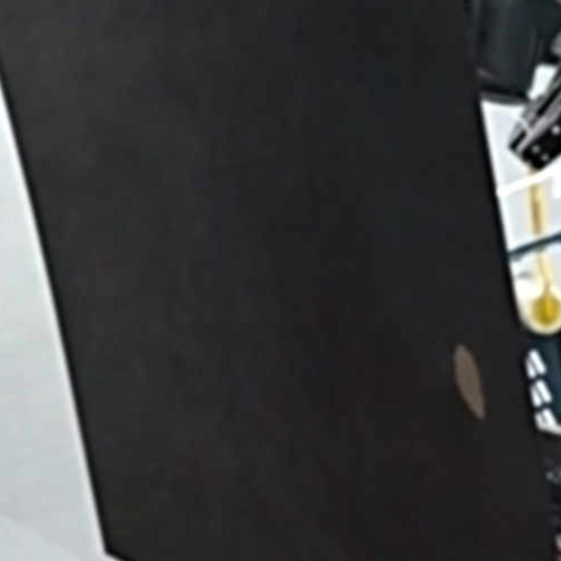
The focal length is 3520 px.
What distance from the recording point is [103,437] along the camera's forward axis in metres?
2.993

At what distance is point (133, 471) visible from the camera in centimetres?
295.3

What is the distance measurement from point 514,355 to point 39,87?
0.688m

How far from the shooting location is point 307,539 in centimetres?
266.9

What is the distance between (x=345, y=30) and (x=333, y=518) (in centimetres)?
42.3

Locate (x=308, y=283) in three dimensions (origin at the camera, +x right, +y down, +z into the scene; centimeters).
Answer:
(2.0, 0.2, 254.1)

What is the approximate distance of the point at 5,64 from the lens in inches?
115.90

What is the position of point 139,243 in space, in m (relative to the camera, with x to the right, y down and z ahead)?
(-0.111, -0.029, 2.789)

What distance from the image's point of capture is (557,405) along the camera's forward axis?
3060 mm

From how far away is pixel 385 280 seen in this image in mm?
2446

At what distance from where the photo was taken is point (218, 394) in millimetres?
2735

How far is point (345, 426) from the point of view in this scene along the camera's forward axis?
8.403ft

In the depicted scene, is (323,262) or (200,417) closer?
(323,262)

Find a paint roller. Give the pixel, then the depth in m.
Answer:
[534, 288], 2.930 m

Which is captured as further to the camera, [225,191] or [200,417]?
[200,417]

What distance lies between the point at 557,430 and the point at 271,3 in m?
0.471

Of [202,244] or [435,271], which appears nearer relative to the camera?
[435,271]

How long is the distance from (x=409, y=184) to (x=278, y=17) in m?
0.164
